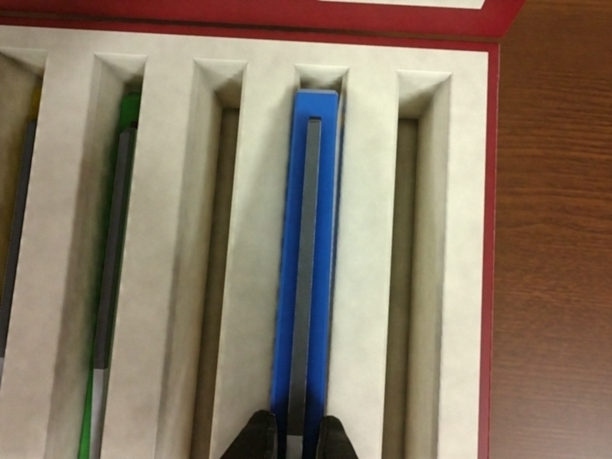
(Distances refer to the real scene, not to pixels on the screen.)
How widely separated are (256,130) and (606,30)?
183mm

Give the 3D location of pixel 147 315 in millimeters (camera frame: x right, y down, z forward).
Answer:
(-41, 22, 111)

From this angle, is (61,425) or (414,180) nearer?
(61,425)

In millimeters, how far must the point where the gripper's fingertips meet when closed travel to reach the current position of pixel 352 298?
37

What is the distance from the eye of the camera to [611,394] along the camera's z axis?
0.18 m

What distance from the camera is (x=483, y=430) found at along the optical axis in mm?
106

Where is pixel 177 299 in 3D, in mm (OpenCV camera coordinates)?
(-34, 19, 114)

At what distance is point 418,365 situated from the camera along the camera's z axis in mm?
126

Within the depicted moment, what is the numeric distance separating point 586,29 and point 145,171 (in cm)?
20.5

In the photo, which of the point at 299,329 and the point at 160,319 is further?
the point at 160,319

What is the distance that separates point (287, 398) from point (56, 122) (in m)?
0.10

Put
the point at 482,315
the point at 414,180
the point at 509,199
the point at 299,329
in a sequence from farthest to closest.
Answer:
the point at 509,199, the point at 414,180, the point at 482,315, the point at 299,329

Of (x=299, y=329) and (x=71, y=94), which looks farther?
(x=71, y=94)

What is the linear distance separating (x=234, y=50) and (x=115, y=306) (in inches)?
3.14

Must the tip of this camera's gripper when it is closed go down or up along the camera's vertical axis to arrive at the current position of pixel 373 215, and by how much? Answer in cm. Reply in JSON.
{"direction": "up", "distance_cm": 4.8}

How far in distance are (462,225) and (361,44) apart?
0.06 meters

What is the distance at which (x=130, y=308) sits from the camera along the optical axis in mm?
111

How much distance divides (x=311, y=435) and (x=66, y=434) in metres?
0.07

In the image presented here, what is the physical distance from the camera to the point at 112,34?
0.12 metres

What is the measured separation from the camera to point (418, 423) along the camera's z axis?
12.2 cm

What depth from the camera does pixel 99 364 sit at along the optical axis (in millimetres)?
118

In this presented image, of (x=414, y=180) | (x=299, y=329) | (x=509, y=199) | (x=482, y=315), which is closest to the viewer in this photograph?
(x=299, y=329)

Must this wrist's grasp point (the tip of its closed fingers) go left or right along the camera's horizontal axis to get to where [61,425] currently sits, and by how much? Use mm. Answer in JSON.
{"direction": "left", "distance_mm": 62}

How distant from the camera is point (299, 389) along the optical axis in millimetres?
82

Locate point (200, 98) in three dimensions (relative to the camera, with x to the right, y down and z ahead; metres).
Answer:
(-0.030, -0.038, 0.123)

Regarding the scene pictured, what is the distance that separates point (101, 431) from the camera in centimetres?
12.0

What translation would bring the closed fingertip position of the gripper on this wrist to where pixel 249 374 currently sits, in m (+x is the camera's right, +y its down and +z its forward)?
(-0.012, -0.008, 0.019)
